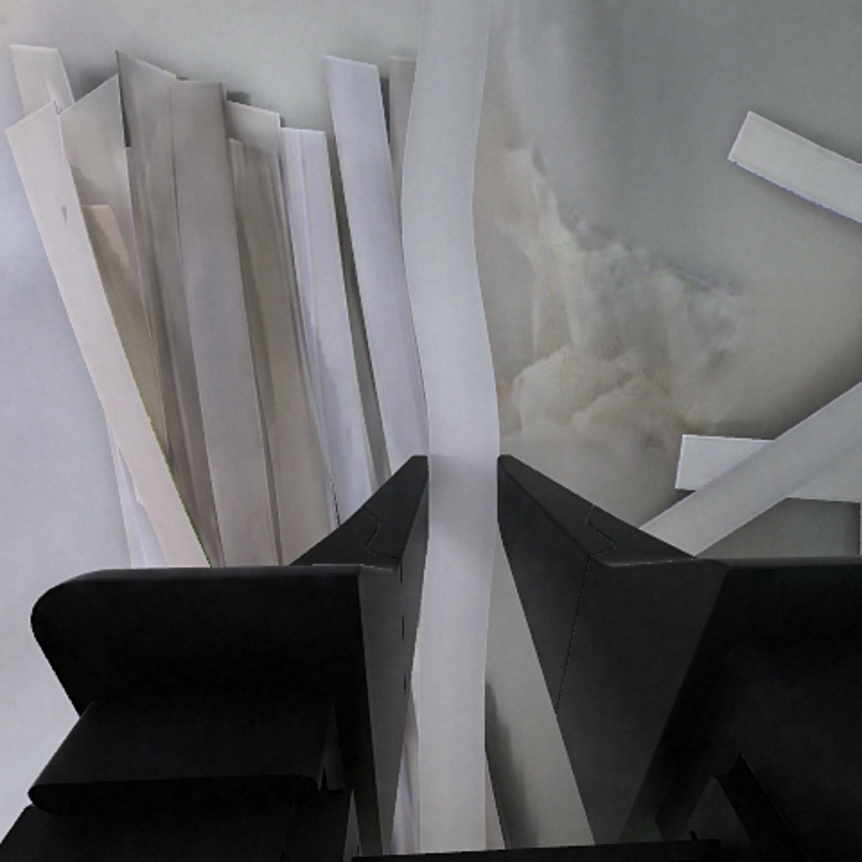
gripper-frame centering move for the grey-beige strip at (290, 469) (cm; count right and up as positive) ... -5.5, -1.4
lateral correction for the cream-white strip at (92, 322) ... left
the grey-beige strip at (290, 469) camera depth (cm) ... 14.1
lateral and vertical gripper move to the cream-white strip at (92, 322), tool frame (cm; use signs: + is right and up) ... -11.8, 3.3
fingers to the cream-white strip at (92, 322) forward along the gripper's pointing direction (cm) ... 4.8
